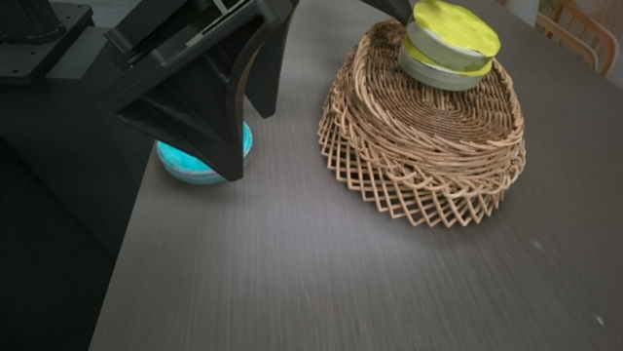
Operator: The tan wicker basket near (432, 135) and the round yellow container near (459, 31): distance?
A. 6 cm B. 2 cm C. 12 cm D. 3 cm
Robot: C
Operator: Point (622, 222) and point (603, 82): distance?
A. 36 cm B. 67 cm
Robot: A
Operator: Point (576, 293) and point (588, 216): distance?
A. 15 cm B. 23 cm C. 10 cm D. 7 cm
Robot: C
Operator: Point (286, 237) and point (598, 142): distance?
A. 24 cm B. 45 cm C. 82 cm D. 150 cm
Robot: B
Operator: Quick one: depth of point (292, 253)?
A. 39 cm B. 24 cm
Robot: B
